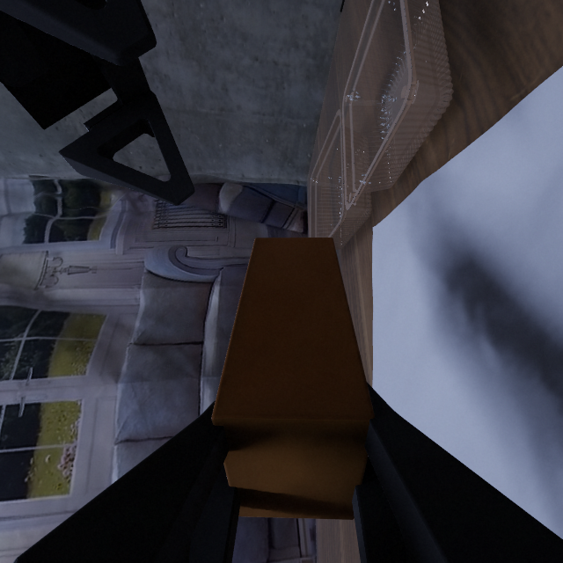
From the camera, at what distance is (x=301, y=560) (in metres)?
0.528

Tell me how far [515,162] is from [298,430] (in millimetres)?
157

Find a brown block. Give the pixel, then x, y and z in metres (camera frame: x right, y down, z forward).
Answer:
(311, 420), at (0.007, 0.032, 0.072)

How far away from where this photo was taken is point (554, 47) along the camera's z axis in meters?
0.134

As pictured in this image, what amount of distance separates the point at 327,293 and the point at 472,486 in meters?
0.071

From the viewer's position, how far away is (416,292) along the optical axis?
23.5 cm

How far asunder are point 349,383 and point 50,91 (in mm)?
223

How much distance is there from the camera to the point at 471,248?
177 mm

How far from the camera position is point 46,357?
0.602 meters

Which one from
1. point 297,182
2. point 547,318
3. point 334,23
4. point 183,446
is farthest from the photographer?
point 297,182

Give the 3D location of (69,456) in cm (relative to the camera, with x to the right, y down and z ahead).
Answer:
(-37.1, 30.5, 54.8)

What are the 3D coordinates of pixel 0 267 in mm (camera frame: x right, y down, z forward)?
(-655, -32, 732)

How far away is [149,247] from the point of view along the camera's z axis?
0.771 metres

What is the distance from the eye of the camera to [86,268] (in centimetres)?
76.2

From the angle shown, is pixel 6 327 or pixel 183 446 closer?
pixel 183 446

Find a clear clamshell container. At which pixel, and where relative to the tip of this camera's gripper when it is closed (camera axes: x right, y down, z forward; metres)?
[383,82], offset (0.095, -0.232, 0.196)

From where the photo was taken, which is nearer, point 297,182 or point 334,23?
point 334,23

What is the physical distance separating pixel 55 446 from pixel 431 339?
0.652 m

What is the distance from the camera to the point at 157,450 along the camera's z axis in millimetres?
65
